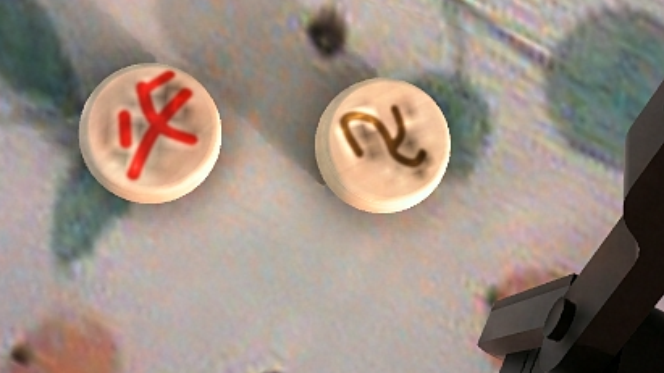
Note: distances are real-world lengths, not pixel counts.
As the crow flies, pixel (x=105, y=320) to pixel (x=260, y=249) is 2.9 centimeters.
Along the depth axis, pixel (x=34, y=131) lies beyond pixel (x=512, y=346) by 5.1 centimeters.
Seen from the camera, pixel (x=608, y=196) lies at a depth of 23.3 centimeters.
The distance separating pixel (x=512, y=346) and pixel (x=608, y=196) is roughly 7.4 centimeters.
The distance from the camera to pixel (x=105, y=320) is 21.4 centimeters.
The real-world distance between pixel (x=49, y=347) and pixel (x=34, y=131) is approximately 3.8 centimeters.
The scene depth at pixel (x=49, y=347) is 21.1 centimeters.
